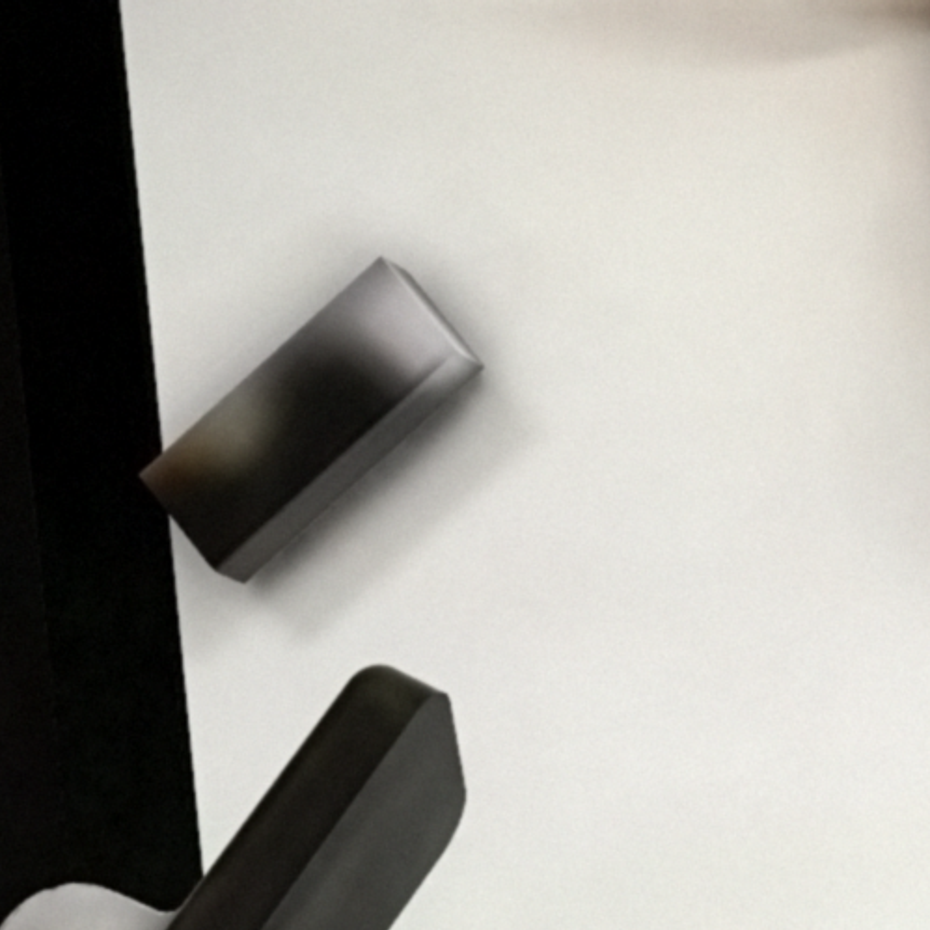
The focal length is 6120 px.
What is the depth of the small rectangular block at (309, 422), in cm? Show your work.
True size ≈ 3.3 cm
Endpoints: (185, 534), (437, 307)
Apparent size = sqrt((437 - 185)^2 + (534 - 307)^2) = 339 px
Depth = focal length * true size / apparent size = 6120 * 3.3 / 339 = 59.6 cm
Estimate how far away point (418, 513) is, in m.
0.596
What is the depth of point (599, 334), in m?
0.593
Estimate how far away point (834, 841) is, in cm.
58.1
